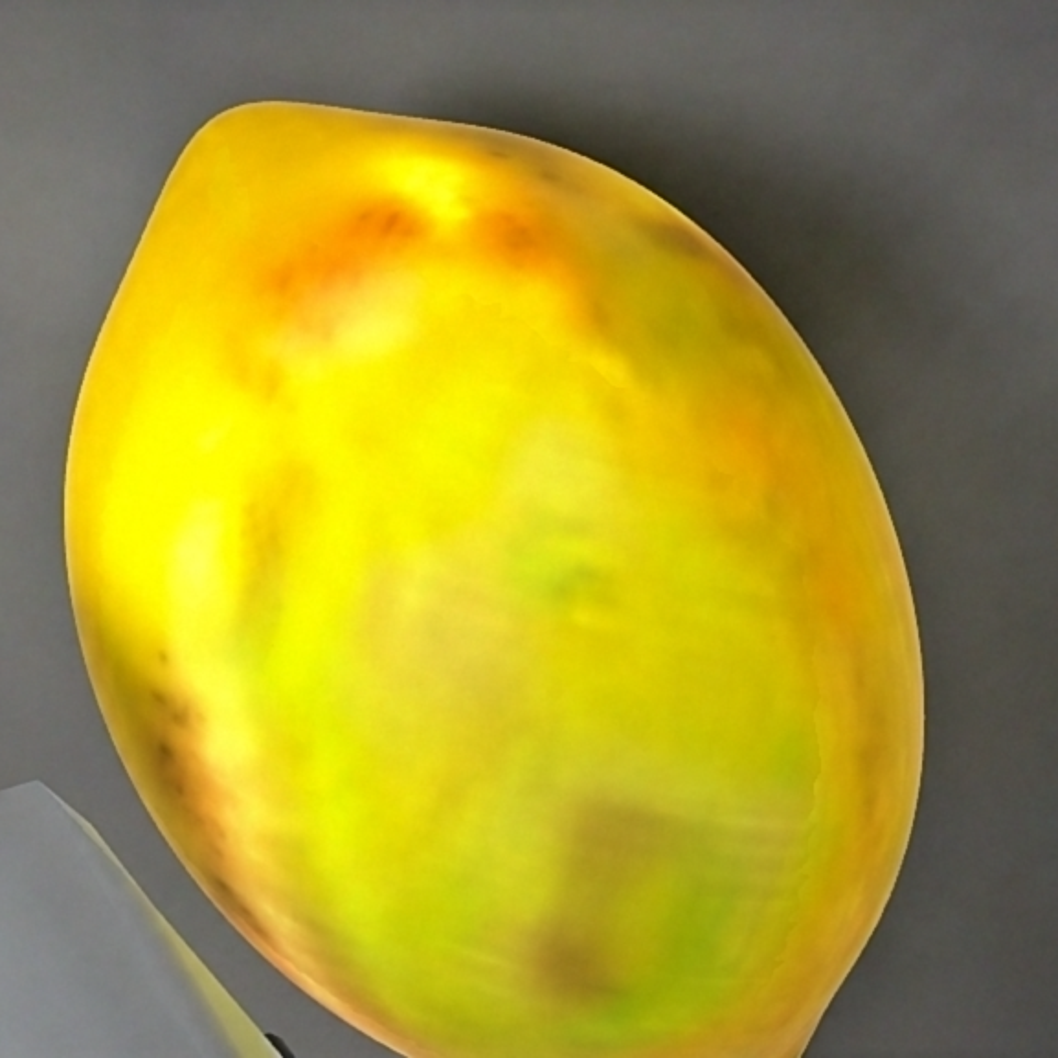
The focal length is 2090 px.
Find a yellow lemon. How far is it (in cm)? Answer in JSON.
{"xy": [316, 553], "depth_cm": 14.2}
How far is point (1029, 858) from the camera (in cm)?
20.7
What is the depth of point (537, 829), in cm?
14.3
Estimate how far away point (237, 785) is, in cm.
14.8
